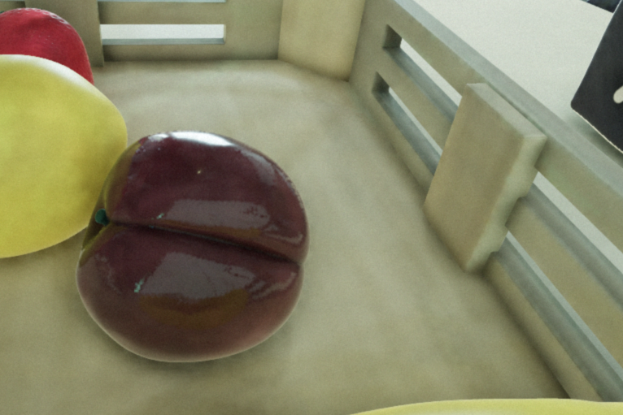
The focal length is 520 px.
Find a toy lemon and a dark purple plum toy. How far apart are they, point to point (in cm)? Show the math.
Toy lemon: at (25, 156), depth ≈ 12.0 cm
Dark purple plum toy: at (222, 209), depth ≈ 10.5 cm
Gap across the image ≈ 4.7 cm
Depth gap = 12.0 − 10.5 = 1.5 cm
Distance = √(gap across the image² + depth gap²) = √(4.7² + 1.5²) = 4.9 cm
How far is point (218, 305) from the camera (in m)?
0.10
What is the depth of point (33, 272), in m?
0.15
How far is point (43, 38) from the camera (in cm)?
19.0
